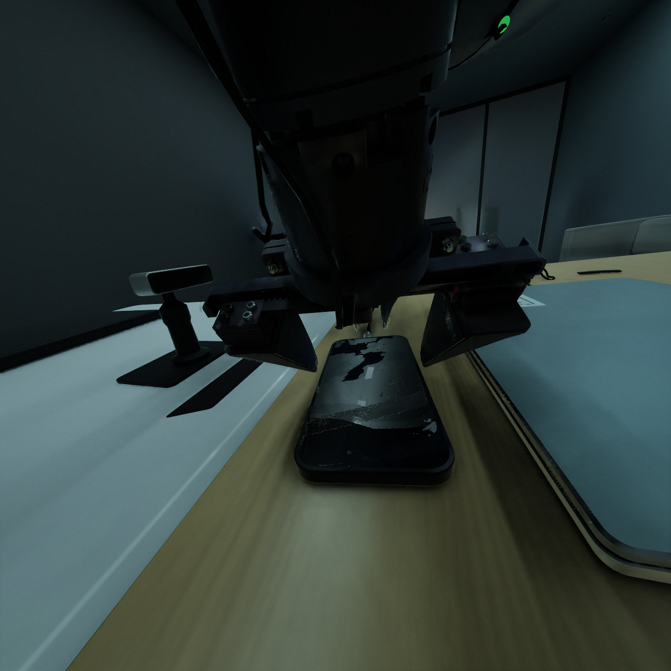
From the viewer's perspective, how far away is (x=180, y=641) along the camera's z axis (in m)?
0.072

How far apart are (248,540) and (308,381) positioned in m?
0.119

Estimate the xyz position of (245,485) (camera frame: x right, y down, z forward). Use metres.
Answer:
(-0.047, 0.078, 0.119)

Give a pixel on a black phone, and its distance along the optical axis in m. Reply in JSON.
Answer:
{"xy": [341, 434], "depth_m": 0.128}

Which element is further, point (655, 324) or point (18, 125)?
point (18, 125)

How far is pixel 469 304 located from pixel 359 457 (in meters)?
0.095

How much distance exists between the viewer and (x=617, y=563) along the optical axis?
0.066 metres

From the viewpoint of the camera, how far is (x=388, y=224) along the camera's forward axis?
7.1 cm

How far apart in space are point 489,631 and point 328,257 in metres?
0.120

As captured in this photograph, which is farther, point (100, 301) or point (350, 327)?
point (100, 301)

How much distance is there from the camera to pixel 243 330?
0.117m

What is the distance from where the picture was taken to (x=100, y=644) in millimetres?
74

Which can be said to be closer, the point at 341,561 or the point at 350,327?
the point at 341,561

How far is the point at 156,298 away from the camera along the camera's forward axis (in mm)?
1617

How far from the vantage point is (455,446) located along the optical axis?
12.4 centimetres

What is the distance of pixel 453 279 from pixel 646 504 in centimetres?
9.9

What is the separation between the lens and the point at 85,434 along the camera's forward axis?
18.0 cm

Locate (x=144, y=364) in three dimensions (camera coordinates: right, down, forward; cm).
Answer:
(-24.9, 3.7, 29.7)
